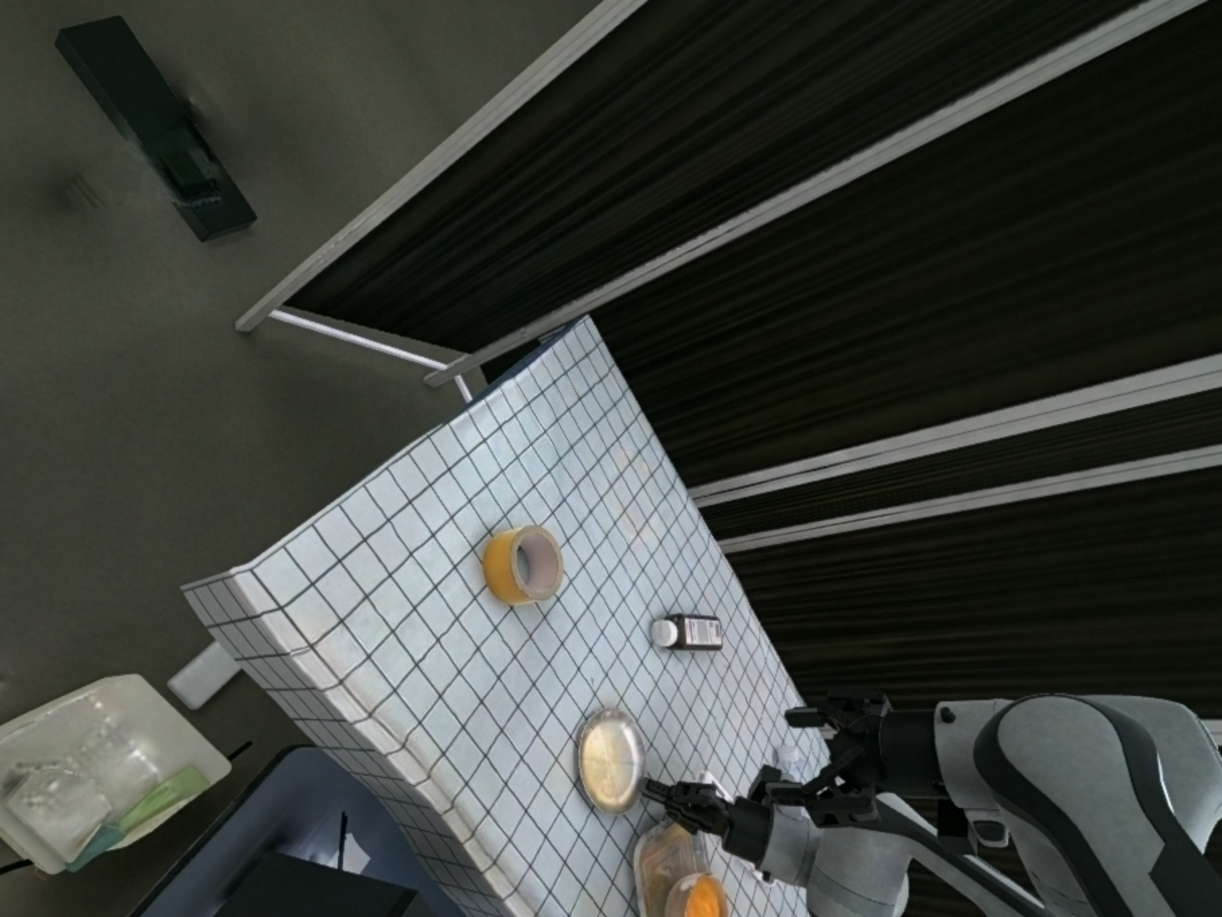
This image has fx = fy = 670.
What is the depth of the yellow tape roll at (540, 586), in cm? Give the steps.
Physical size ≈ 10.8 cm
Edge pixels: (483, 573), (562, 557)
Size in pixels = √((562 - 483)² + (573 - 557)²) = 81 px
Depth = focal length · physical size / size in pixels = 670 · 10.8 / 81 = 89.3 cm
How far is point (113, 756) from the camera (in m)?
0.989
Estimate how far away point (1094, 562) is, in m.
1.477
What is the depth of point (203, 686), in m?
1.207
